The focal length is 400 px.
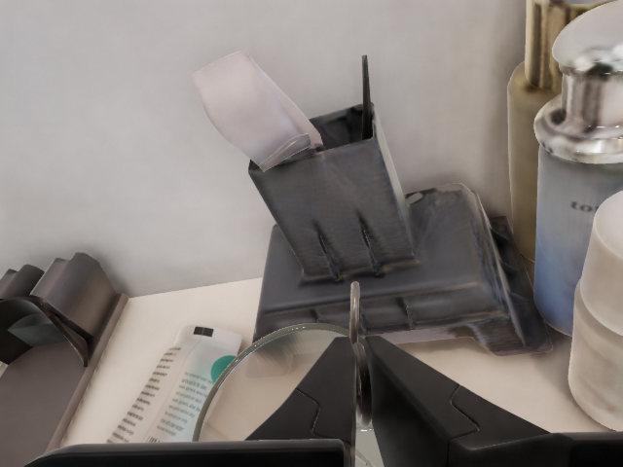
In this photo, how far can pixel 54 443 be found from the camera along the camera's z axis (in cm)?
28.3

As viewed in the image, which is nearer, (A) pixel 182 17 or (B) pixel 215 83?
(B) pixel 215 83

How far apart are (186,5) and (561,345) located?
0.865 ft

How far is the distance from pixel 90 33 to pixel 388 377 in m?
0.239

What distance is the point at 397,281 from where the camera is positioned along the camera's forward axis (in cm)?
21.4

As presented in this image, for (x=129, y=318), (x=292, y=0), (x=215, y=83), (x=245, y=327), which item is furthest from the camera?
(x=129, y=318)

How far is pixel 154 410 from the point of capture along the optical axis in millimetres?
257

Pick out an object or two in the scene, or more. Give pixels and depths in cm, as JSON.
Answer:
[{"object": "dark curved holder", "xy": [8, 351], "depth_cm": 35.3}, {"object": "thin dark rod", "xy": [367, 123], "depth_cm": 18.6}]

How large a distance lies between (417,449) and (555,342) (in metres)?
0.189

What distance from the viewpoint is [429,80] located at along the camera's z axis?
0.713 ft

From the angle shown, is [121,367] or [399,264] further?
[121,367]

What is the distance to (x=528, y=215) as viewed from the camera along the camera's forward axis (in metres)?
0.228

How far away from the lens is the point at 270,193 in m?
0.196

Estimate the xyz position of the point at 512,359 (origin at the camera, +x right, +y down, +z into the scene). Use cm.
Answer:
(10.9, 6.8, 21.8)

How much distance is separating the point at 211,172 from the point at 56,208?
14.5cm

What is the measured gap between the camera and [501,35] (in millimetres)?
198

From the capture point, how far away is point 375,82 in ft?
0.726

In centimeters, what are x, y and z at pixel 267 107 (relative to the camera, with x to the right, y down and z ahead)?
(-1.9, -5.4, 17.4)
